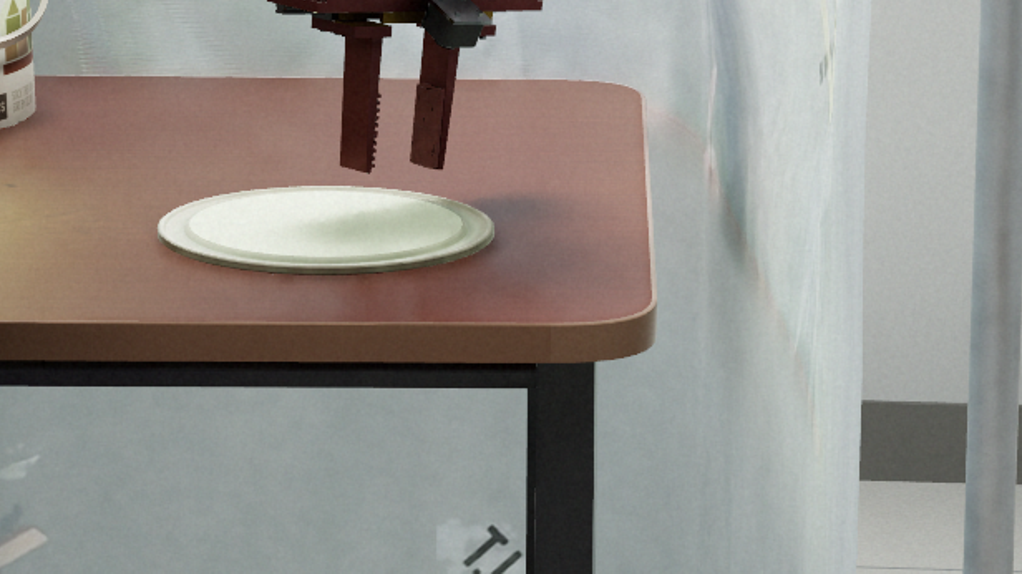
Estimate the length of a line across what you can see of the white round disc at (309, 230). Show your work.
Real size ≈ 18.0 cm
Endpoints: (157, 230), (494, 230)
Apparent size = 494 − 157 = 337 px
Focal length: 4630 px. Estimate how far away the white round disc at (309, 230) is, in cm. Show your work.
Depth = focal length × real size ÷ apparent size = 4630 × 18.0 ÷ 337 = 247.3 cm
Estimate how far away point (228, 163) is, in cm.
264.1
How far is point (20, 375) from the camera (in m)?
2.352
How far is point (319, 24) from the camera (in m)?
2.464
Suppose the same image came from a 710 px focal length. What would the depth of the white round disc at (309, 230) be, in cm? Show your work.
Depth = focal length × real size ÷ apparent size = 710 × 18.0 ÷ 337 = 37.9 cm
